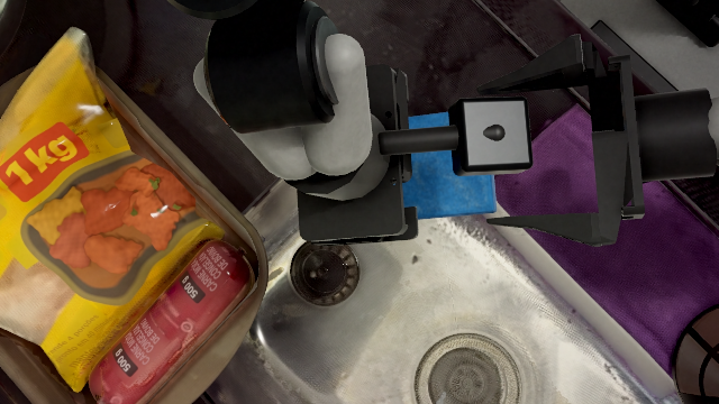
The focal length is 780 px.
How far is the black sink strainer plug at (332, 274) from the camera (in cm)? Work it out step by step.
Actual size ≈ 8.2 cm
Opposite edges: (290, 271), (359, 277)
Apparent size = √((359 − 290)² + (277 − 271)²) = 69 px
Distance from the camera = focal length × actual size / apparent size = 780 × 8.2 / 69 = 92.7 cm
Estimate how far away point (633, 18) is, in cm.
141.3
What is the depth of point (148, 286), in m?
0.729
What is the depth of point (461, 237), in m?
0.898
